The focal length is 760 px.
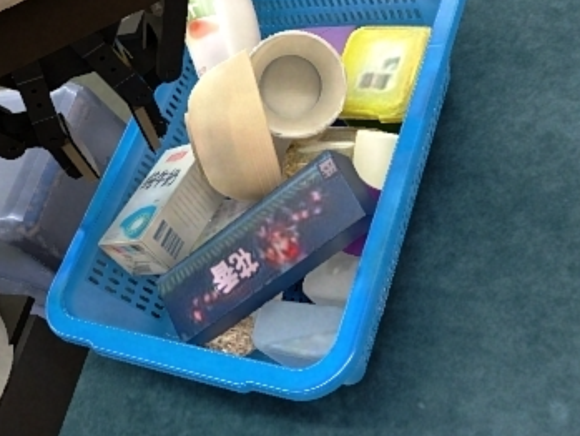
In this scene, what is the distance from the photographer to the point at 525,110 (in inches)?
24.10

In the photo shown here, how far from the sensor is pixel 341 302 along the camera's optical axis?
571 millimetres

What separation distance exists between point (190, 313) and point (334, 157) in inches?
6.07

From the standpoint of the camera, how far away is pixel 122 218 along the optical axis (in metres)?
0.61

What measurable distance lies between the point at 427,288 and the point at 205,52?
0.27 metres

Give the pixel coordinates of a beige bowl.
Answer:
[225, 128]

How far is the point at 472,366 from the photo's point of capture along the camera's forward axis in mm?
532

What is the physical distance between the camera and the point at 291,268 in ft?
1.71

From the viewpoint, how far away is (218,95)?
1.735 feet

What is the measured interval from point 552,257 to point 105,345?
0.32 meters

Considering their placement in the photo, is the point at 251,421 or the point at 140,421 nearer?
the point at 251,421

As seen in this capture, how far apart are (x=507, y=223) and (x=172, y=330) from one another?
0.958ft

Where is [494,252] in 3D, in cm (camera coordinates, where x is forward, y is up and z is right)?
(56.6, -2.5, 15.2)

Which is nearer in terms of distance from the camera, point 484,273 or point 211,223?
point 484,273

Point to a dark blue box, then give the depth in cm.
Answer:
(290, 223), 52.2 cm

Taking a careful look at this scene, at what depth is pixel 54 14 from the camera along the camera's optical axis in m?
0.24

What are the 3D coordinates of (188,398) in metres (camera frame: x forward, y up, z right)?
(0.621, -0.145, -0.082)

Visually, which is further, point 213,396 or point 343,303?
point 213,396

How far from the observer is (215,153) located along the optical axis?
0.53 m

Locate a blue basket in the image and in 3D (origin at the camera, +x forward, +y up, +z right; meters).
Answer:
[67,297], at (0.586, -0.060, -0.170)
